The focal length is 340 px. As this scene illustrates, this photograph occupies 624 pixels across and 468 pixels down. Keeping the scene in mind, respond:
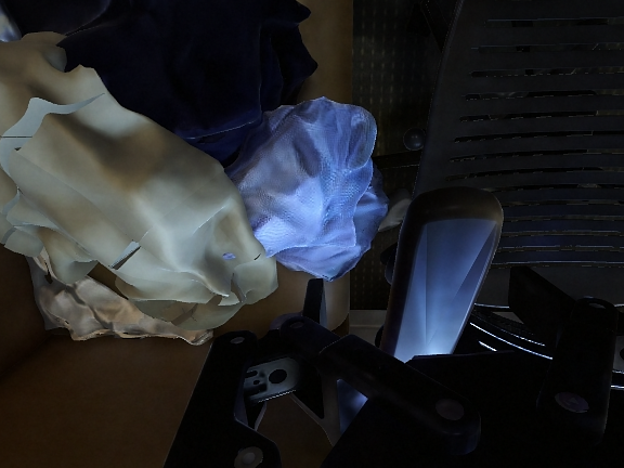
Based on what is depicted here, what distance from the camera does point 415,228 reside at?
0.162 metres

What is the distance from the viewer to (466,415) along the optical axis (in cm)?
6.5

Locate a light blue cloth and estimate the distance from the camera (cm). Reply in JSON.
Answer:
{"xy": [278, 163], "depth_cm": 40.2}

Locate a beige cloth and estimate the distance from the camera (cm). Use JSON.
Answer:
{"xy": [88, 160], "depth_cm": 27.0}

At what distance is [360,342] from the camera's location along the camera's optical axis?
0.092 metres

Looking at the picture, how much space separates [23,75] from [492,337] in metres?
0.470

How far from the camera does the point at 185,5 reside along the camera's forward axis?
0.294 metres

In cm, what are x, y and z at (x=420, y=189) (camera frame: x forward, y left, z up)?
(44.1, -14.8, 6.0)

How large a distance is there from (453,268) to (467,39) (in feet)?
1.085

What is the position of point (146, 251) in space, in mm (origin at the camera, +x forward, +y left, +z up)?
(326, 148, -16)

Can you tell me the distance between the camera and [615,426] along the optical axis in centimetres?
6.4

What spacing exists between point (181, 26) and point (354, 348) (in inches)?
12.73

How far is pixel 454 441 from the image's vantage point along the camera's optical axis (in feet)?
0.204

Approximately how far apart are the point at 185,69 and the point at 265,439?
0.346m

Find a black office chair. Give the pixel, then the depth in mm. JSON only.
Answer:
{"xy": [465, 223], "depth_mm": 154}

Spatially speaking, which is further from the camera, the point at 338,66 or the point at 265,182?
the point at 338,66

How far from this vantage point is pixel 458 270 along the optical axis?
0.575 feet

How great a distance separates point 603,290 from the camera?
0.486m

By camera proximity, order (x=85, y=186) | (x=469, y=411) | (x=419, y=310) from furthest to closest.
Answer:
(x=85, y=186)
(x=419, y=310)
(x=469, y=411)

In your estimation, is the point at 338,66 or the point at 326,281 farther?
the point at 326,281
